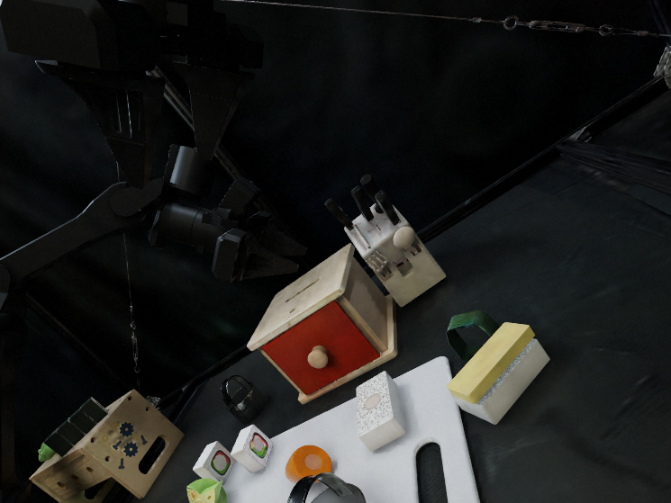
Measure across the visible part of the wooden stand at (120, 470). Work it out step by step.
Real size ≈ 13.2 cm
Opposite edges: (85, 435), (144, 494)
Size in the image = √((144 - 85)² + (494 - 435)²) = 83 px
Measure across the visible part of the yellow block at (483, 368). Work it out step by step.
Real size ≈ 7.8 cm
Opposite edges: (458, 398), (522, 324)
Size in the image = √((522 - 458)² + (398 - 324)²) = 98 px
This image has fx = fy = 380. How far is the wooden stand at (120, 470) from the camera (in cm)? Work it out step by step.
Distance from the camera = focal length · real size / size in the image = 380 · 13.2 / 83 = 60.4 cm
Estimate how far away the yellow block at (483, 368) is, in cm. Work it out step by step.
Distance from the camera = focal length · real size / size in the image = 380 · 7.8 / 98 = 30.2 cm
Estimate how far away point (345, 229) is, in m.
0.51
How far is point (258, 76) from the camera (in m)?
0.62
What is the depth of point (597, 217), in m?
0.40
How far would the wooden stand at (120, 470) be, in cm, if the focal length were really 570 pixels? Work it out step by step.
Distance from the camera = focal length · real size / size in the image = 570 · 13.2 / 83 = 90.7 cm
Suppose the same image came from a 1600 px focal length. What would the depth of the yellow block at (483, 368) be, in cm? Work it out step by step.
Distance from the camera = focal length · real size / size in the image = 1600 · 7.8 / 98 = 127.3 cm
